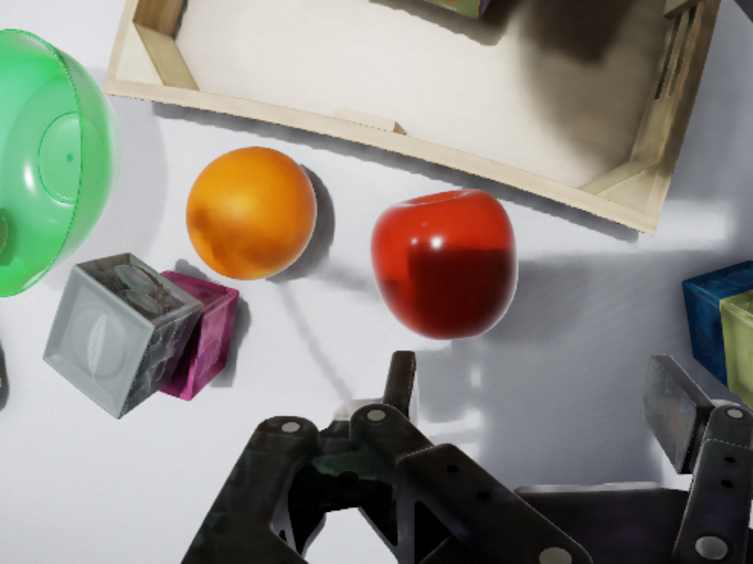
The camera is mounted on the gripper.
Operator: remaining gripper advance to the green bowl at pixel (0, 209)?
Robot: 0.127 metres.
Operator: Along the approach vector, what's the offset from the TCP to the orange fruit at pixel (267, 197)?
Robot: 0.087 metres.
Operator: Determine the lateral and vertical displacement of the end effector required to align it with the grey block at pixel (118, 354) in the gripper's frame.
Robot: 0.178 metres to the left; 0.015 metres down.
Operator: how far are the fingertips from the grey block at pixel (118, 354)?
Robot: 0.183 metres.
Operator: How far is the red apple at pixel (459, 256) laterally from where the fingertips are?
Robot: 0.021 metres to the left.
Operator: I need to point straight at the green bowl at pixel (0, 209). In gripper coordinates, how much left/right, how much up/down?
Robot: 0.328 metres to the left; 0.053 metres up.
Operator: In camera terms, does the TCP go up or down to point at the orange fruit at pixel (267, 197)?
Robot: Up.
